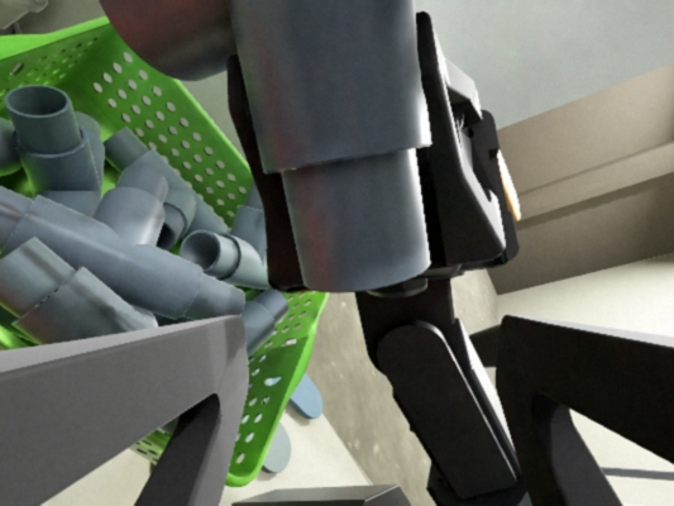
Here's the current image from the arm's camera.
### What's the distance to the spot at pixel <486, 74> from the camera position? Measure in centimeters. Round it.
33 cm.

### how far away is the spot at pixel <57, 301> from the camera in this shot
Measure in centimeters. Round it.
19 cm.

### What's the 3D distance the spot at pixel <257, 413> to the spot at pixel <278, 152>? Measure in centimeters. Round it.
29 cm.

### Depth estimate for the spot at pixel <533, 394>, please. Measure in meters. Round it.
0.06 m.

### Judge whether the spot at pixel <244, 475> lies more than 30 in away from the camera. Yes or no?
No.

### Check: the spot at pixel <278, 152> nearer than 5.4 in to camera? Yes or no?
Yes.

